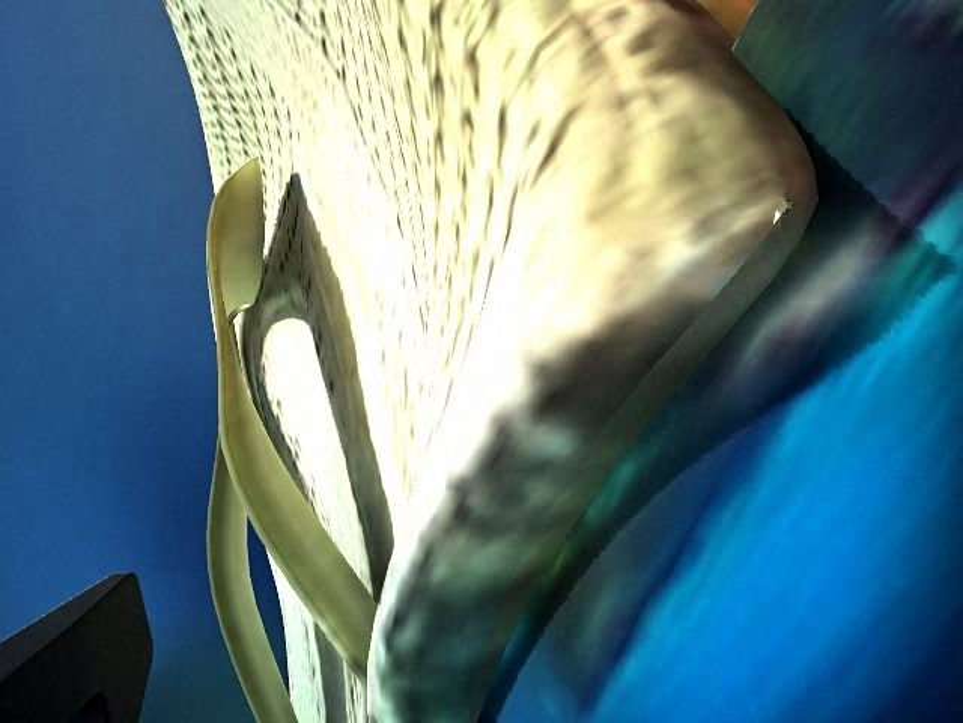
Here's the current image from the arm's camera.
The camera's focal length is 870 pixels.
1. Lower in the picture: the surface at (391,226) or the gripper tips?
The gripper tips
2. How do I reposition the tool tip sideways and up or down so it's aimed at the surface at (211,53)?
0.097 m to the left, then 0.034 m up
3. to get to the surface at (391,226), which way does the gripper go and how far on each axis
0.018 m to the left, then 0.018 m up, then 0.105 m forward
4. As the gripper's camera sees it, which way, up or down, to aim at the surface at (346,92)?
Up
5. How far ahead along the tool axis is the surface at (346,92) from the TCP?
0.142 m
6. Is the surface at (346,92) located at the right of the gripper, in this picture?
No
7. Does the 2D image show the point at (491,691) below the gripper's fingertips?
Yes
